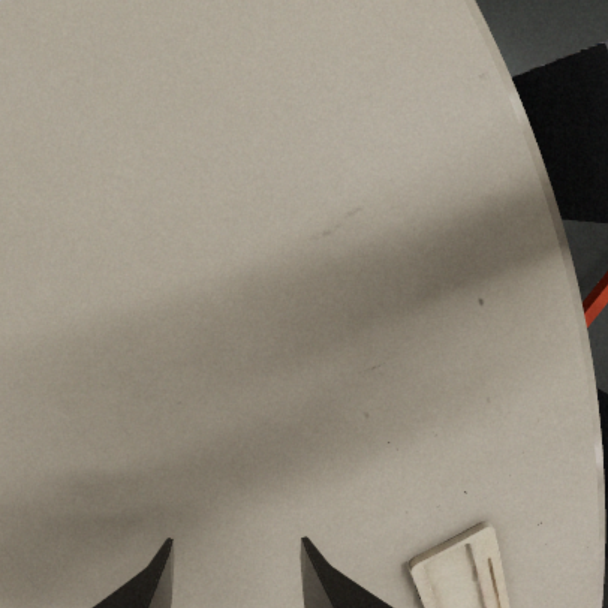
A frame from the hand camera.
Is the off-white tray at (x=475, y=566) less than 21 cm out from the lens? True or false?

false

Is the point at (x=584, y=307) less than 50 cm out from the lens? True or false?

false

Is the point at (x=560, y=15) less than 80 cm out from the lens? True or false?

false

